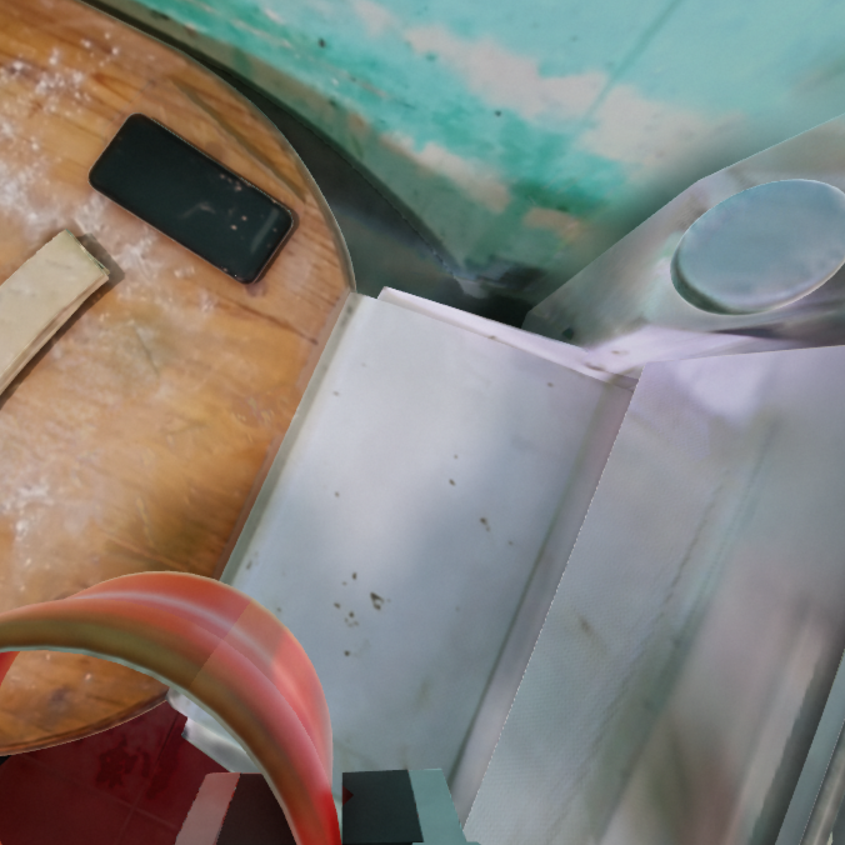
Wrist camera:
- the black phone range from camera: 0.420 metres.
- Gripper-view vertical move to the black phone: Up.
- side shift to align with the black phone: Left 0.116 metres.
